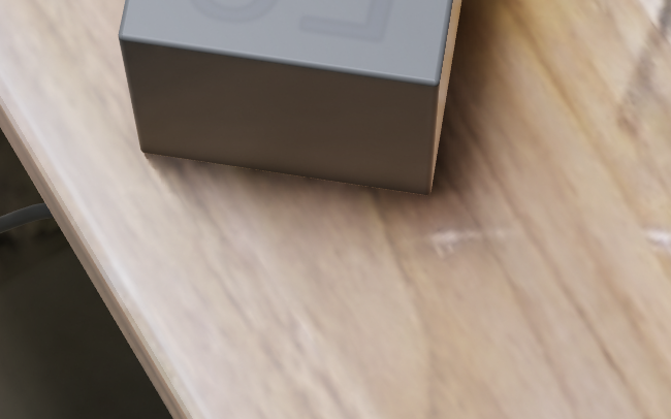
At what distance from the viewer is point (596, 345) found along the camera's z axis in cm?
47.9

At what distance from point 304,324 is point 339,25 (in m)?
0.062

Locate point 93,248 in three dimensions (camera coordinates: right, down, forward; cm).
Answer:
(-4.2, 0.7, 48.6)

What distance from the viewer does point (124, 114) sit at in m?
0.494

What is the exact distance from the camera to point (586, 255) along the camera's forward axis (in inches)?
19.08

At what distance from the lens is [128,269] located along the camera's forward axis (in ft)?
1.589

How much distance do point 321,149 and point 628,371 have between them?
0.214 feet

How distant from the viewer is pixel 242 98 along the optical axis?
458 millimetres

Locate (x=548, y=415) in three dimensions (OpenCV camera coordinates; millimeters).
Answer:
(36, 35, 475)

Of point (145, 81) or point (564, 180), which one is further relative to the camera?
point (564, 180)

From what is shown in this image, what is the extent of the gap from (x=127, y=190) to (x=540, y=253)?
0.073 meters

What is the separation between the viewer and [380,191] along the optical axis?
489 millimetres

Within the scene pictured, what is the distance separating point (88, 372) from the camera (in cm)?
135.1

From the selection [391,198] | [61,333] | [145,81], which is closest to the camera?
[145,81]

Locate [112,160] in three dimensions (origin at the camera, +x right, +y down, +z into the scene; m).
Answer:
(-0.040, -0.009, 0.491)

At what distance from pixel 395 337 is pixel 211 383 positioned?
33mm

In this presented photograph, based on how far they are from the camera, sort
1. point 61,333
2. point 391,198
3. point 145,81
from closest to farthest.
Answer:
point 145,81 → point 391,198 → point 61,333

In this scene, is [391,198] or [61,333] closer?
[391,198]

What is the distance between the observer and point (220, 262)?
0.485 metres

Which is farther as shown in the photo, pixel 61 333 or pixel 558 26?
pixel 61 333

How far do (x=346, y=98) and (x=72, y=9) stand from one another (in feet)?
0.238

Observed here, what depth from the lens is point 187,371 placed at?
0.478 m
